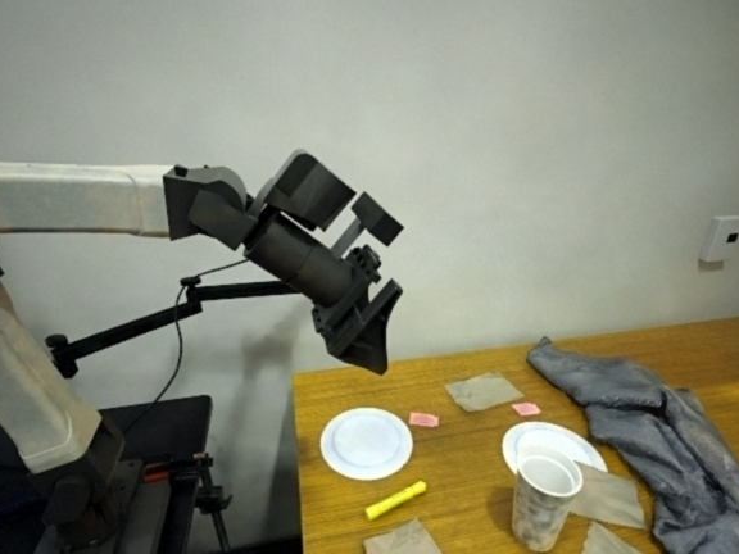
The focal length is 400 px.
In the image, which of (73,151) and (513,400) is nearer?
(73,151)

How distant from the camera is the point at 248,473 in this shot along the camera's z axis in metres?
1.166

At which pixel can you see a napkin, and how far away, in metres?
(462, 394), 0.960 metres

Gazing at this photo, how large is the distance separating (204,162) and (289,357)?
51.1cm

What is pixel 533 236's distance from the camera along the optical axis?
105.1 centimetres

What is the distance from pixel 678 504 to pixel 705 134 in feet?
2.917

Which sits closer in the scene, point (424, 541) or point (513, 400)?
point (424, 541)

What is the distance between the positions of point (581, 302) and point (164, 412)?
3.598 ft

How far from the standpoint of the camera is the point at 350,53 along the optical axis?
79.3 cm

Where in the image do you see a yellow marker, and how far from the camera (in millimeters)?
(373, 513), 673 millimeters

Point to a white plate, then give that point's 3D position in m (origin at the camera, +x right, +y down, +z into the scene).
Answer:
(354, 446), at (-0.031, 0.339, 0.805)

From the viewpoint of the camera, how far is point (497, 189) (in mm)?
976

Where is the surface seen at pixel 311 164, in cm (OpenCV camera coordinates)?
(-5.4, -10.3, 37.0)

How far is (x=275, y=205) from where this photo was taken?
0.371 m

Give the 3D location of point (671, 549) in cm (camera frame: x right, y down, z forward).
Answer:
(45.9, 41.5, 62.5)

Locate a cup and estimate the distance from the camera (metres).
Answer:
(535, 494), 0.581 metres

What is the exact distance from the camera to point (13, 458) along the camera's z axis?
0.662 metres

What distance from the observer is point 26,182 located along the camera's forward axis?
0.317 meters

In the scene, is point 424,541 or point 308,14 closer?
point 424,541

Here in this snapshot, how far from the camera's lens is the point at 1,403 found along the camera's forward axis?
0.385 metres

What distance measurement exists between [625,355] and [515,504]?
67.6cm
